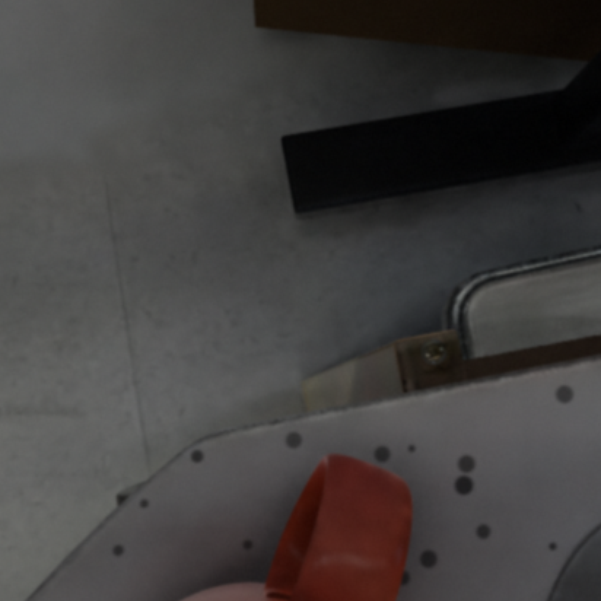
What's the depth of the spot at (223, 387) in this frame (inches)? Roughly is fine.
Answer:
Depth: 26 in.
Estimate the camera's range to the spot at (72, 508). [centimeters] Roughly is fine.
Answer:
That's 65 cm.
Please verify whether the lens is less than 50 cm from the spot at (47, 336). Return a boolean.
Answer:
False
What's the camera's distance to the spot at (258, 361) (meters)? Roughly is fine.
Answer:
It's about 0.68 m away.
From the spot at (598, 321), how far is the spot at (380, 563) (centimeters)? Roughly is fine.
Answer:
It's about 20 cm.
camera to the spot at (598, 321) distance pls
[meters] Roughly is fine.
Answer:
0.25 m or so.
